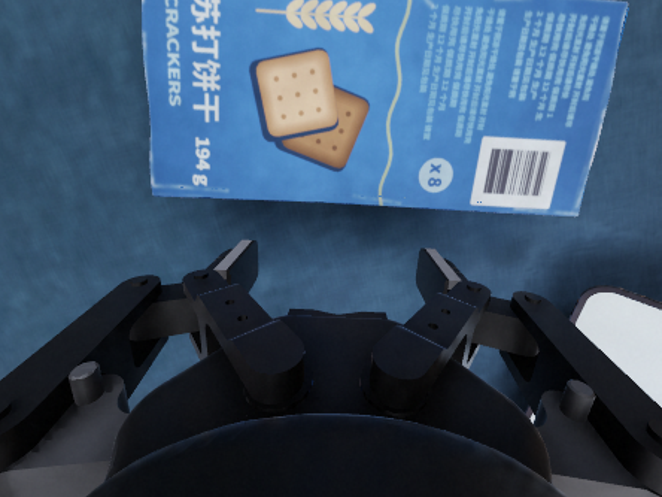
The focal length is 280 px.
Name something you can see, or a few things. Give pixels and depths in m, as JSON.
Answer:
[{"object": "blue cookie box", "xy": [468, 136], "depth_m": 0.123}]

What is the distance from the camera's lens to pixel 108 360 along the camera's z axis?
79 millimetres

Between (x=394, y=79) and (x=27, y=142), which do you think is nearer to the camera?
(x=394, y=79)

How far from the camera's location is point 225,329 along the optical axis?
72 mm

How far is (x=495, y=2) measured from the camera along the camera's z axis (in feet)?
0.343

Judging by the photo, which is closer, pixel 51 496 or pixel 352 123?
pixel 51 496

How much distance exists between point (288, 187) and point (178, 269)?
11.7cm

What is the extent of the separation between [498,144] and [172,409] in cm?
15.2

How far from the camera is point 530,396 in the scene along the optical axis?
88 millimetres

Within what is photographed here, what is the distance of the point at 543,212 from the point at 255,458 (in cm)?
16.2

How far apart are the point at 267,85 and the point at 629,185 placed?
237 millimetres

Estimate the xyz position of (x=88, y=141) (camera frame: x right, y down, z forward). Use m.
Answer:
(-0.150, -0.071, 0.176)

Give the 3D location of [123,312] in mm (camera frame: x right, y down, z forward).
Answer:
(-59, 17, 86)

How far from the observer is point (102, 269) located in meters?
0.205

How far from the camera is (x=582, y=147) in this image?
12.3cm

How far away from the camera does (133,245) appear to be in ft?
0.651

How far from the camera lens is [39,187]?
0.187 m

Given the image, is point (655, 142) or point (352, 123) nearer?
point (352, 123)
